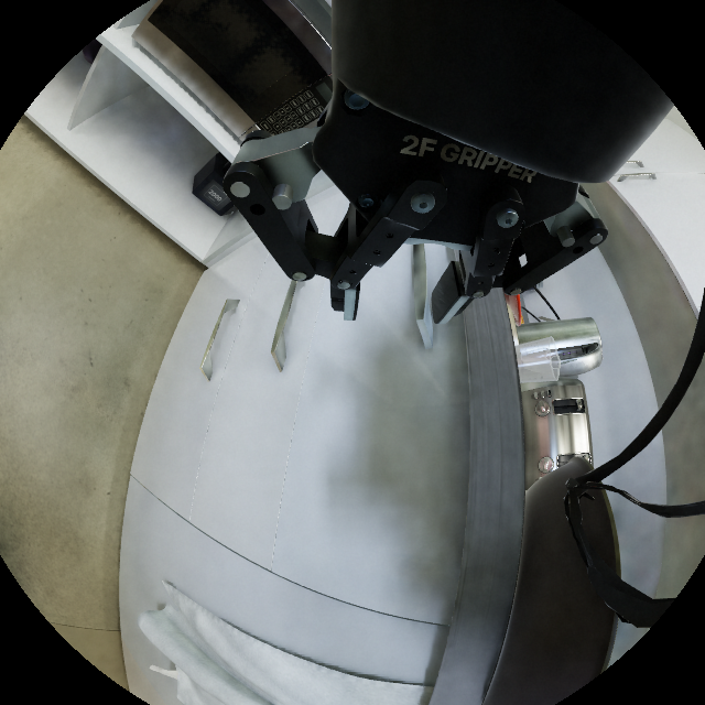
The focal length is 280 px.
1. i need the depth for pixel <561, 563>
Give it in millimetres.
95
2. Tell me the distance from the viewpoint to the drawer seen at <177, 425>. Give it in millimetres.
462
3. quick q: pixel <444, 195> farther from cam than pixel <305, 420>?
No.
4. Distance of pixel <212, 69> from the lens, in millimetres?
309
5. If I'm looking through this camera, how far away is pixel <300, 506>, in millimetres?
252
